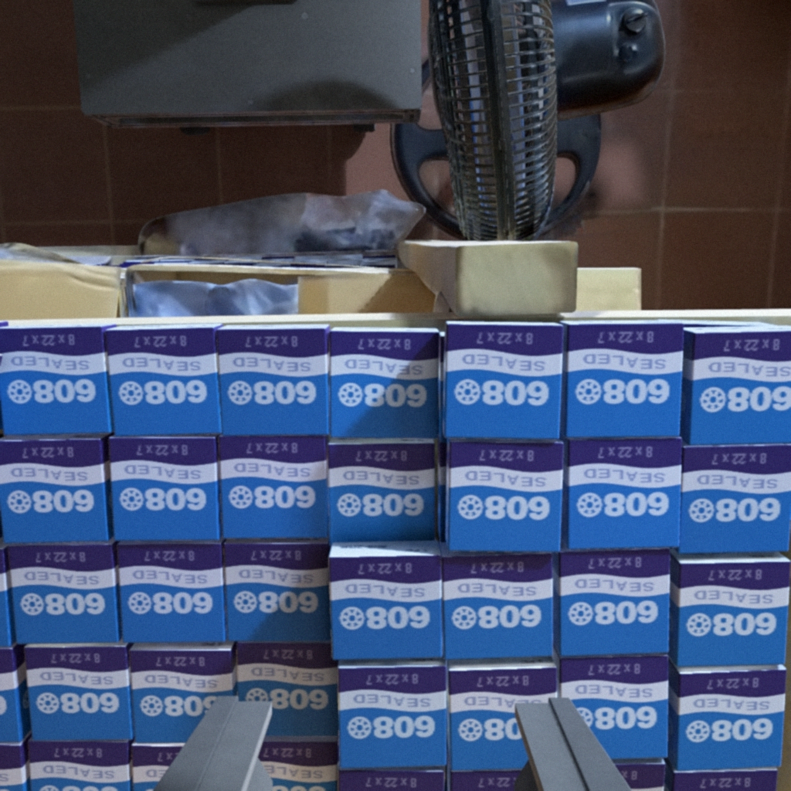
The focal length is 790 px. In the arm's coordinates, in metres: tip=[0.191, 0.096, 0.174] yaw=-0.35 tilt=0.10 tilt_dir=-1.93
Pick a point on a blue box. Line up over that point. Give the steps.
Blue box: at (395, 583)
Spot straight below the gripper: (394, 597)
Offset right in the image ≈ 0.001 m
Offset up in the image ≈ 0.004 m
Image right, in the arm's axes = (cos(yaw), sin(yaw)) = (cos(-0.35), sin(-0.35)) = (0.939, -0.343)
Image up, in the arm's axes = (-sin(yaw), cos(yaw)) = (0.343, 0.939)
Move = offset right × image right + offset up × image up = 0.001 × (0.939, -0.343) + 0.004 × (0.343, 0.939) = (0.002, 0.003) m
Target = tip + move = (0.191, 0.096) + (0.002, 0.003) = (0.193, 0.099) m
Distance to move = √(0.002² + 0.003²) = 0.004 m
Already lined up (within 0.02 m)? 0.004 < 0.02, so yes
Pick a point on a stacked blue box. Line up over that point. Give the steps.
Stacked blue box: at (517, 401)
Spot straight below the gripper: (394, 597)
Offset right in the image ≈ 0.038 m
Offset up in the image ≈ 0.064 m
Image right, in the arm's axes = (cos(yaw), sin(yaw)) = (cos(-0.35), sin(-0.35)) = (0.939, -0.343)
Image up, in the arm's axes = (-sin(yaw), cos(yaw)) = (0.343, 0.939)
Move = offset right × image right + offset up × image up = 0.038 × (0.939, -0.343) + 0.064 × (0.343, 0.939) = (0.058, 0.047) m
Target = tip + move = (0.191, 0.096) + (0.058, 0.047) = (0.249, 0.143) m
Distance to move = √(0.058² + 0.047²) = 0.075 m
Already lined up (within 0.02 m)? 0.075 ≥ 0.02, so no
